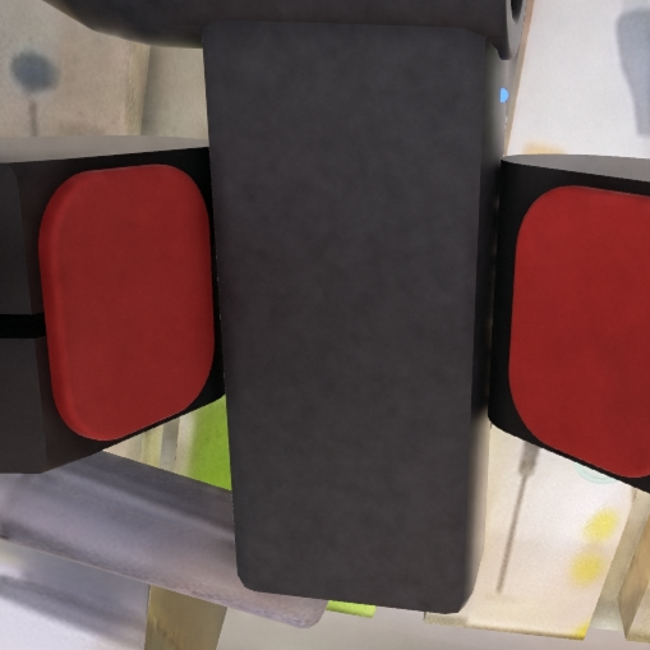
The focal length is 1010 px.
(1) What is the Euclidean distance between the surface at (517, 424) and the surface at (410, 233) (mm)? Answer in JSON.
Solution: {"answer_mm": 31}
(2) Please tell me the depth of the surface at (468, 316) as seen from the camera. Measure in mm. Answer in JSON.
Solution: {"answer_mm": 140}
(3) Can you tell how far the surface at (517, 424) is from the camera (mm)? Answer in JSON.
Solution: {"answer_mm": 141}
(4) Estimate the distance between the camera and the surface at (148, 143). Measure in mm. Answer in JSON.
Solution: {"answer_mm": 152}
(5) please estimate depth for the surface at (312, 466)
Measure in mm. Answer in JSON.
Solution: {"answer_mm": 153}
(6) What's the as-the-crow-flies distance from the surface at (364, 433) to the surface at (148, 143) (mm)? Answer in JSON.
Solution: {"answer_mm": 52}
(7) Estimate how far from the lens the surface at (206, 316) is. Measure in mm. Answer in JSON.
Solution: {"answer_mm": 150}
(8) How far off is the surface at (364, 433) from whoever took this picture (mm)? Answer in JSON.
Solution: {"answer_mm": 149}
